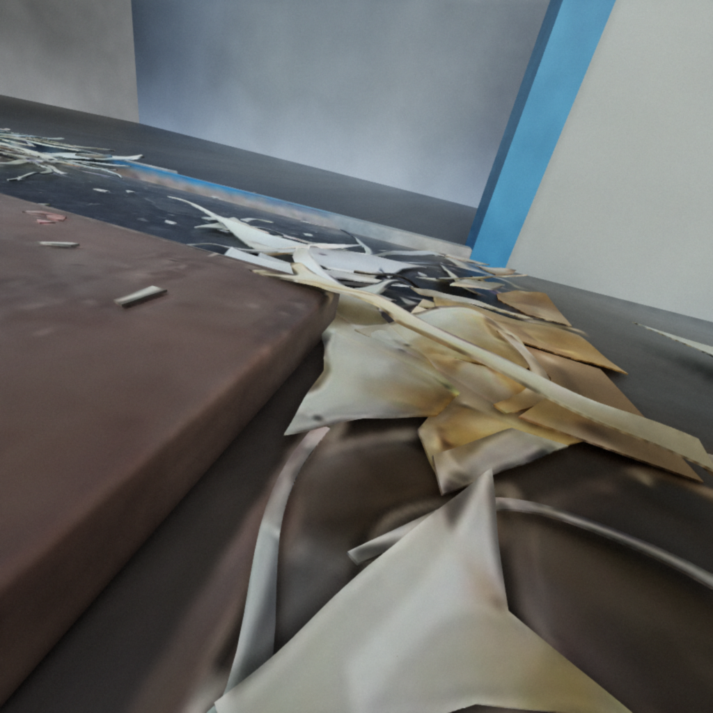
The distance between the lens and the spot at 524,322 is 351 mm.
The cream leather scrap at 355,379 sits 186 mm from the camera.
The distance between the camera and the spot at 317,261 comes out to 356 mm.
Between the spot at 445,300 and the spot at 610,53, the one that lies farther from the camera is the spot at 610,53.
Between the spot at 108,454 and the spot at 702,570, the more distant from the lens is the spot at 702,570.
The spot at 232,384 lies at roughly 123 mm from the camera.
